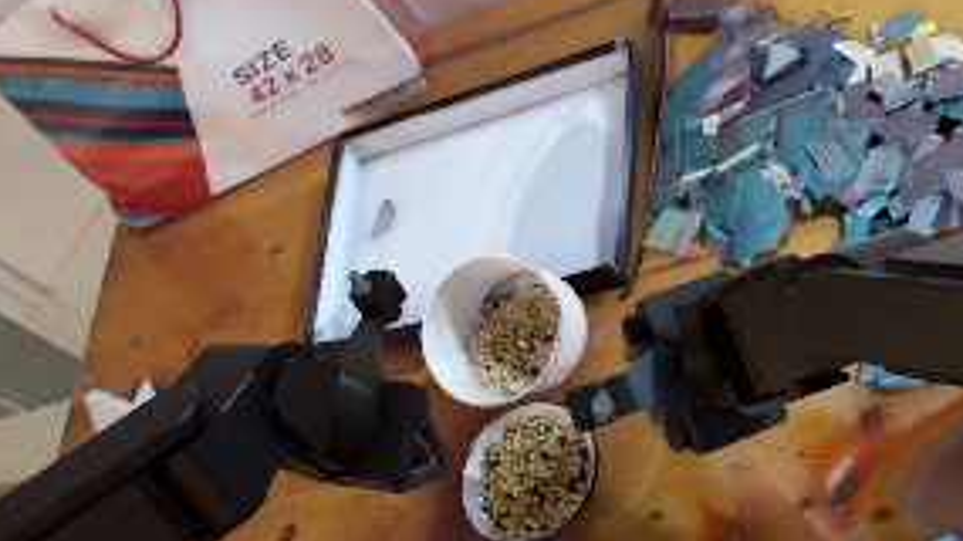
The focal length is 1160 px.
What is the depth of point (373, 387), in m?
0.736
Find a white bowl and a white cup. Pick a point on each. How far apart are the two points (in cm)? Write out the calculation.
White bowl: at (474, 475), depth ≈ 90.1 cm
White cup: at (444, 322), depth ≈ 93.5 cm
Gap in the image plane ≈ 12.2 cm
Depth gap = 93.5 - 90.1 = 3.4 cm
Straight-line distance = √(gap in the image plane² + depth gap²) = √(12.2² + 3.4²) = 12.7 cm
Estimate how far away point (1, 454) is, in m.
2.438
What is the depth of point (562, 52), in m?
1.103
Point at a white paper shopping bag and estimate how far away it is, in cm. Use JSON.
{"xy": [231, 59], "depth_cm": 118.3}
